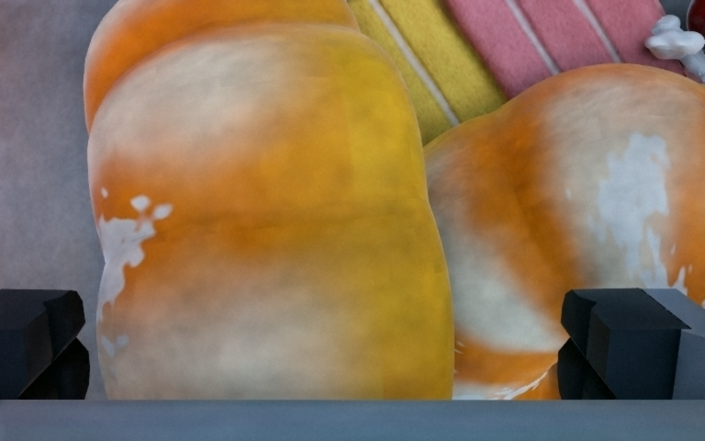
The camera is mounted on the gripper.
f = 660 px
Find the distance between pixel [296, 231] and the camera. Maybe 3 in.
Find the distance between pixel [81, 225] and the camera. Maybe 6 in.
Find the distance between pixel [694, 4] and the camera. Maybe 5 in.
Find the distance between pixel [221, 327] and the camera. Maybe 3 in.
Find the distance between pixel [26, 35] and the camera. Maybe 5 in.
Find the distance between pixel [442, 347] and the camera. Maybe 3 in.
